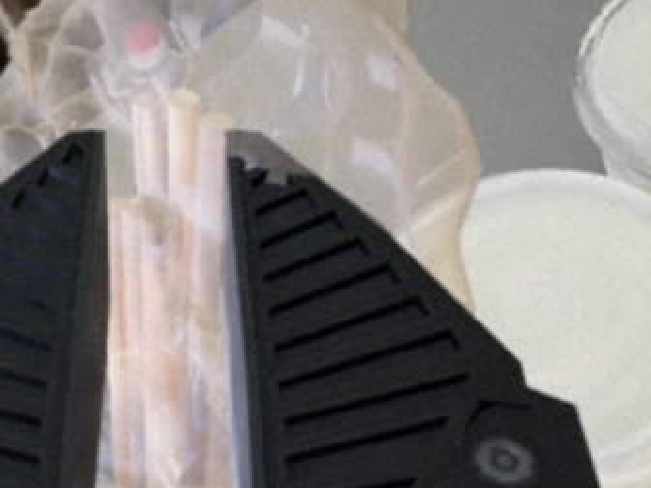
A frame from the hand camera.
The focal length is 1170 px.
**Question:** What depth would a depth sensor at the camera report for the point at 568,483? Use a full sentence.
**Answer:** The point at 568,483 is at a depth of 104 millimetres.

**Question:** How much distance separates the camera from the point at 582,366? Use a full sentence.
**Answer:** The depth at the point at 582,366 is 249 millimetres.

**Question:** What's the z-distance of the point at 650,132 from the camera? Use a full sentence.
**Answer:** From where the picture was taken, the point at 650,132 is about 282 millimetres away.

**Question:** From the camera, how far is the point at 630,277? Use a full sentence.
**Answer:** The point at 630,277 lies at roughly 260 millimetres from the camera.

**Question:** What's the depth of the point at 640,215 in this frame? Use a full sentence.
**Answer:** The camera's distance to the point at 640,215 comes out to 271 millimetres.

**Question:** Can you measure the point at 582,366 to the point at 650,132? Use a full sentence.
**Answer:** Taking depth into account, the point at 582,366 and the point at 650,132 are 65 millimetres apart.

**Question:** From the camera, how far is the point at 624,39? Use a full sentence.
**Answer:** The point at 624,39 appears at a camera distance of 308 millimetres.

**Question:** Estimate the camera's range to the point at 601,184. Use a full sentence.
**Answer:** The distance between the lens and the point at 601,184 is 275 millimetres.

